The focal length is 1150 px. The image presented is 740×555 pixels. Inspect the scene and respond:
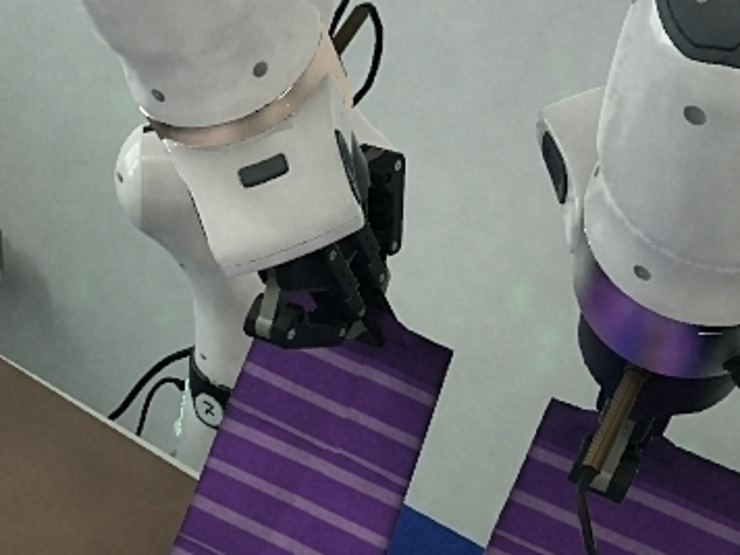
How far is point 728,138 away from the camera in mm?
311

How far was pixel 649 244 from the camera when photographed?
373 mm

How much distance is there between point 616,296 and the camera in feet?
1.343

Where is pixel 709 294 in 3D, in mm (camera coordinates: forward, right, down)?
(382, 113, 6)

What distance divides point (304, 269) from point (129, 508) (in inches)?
19.24

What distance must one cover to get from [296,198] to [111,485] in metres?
0.614

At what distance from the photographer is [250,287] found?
1050 mm

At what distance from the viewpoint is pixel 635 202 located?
359mm

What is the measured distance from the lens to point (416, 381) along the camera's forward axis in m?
0.673

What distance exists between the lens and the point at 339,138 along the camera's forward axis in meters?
0.488

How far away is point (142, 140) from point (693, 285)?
0.692 metres

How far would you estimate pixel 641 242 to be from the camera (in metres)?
0.378

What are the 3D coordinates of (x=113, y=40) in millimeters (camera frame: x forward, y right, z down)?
(453, -98, -90)

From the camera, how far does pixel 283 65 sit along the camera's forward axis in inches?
18.69

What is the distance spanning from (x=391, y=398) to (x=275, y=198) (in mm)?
233

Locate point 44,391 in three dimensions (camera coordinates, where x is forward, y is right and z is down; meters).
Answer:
(1.121, -0.314, 0.111)
